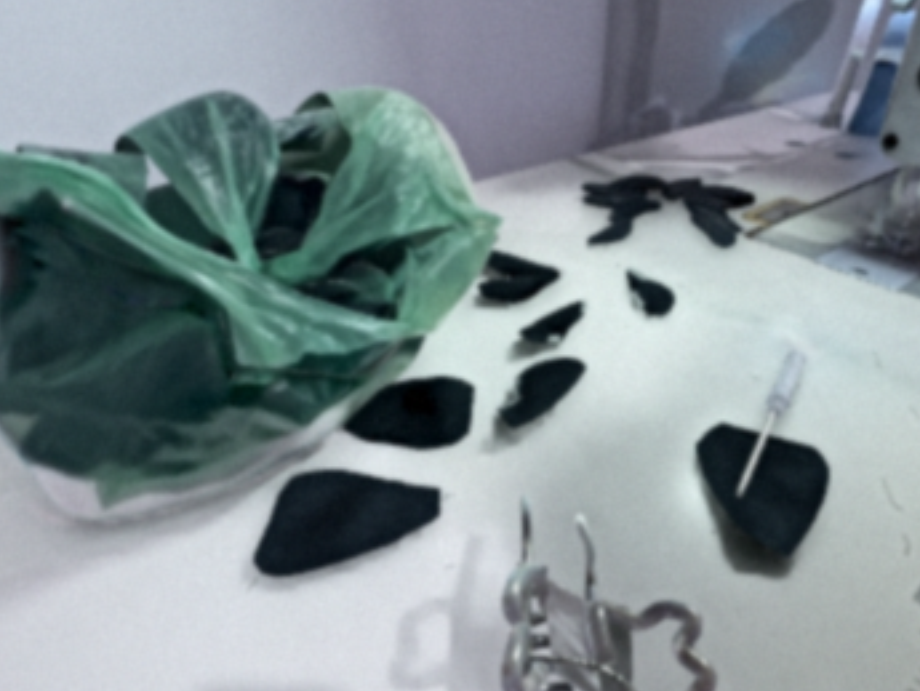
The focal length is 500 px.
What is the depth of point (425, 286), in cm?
25.2
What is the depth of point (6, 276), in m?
0.186
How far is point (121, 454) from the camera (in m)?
0.202
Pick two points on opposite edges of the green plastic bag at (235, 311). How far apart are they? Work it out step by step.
Real size: about 18.0 cm
Opposite edges: (192, 96), (268, 471)
Apparent size = sqrt((268 - 192)^2 + (471 - 96)^2) = 383 px
